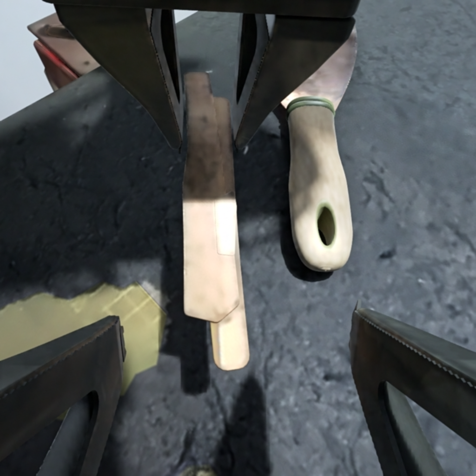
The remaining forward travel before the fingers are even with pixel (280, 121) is 15.3 centimeters.
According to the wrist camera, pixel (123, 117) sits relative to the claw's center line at 4.3 centimeters up.
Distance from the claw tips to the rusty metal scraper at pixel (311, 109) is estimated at 14.7 centimeters.
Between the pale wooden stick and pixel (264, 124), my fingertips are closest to the pale wooden stick.
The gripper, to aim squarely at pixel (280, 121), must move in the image up.
